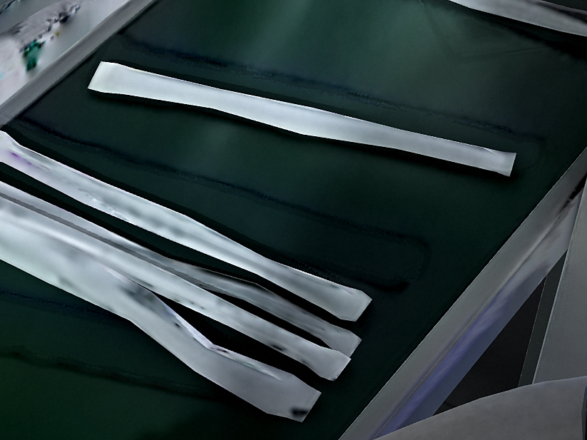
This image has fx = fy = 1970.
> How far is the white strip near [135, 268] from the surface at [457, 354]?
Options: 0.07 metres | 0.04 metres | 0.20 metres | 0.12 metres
0.20 metres
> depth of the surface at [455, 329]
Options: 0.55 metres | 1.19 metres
1.19 metres
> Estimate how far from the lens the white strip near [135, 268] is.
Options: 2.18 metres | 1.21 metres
1.21 metres
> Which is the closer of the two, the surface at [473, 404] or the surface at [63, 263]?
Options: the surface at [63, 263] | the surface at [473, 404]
the surface at [473, 404]
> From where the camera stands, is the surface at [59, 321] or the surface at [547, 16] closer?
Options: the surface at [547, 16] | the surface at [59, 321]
the surface at [59, 321]
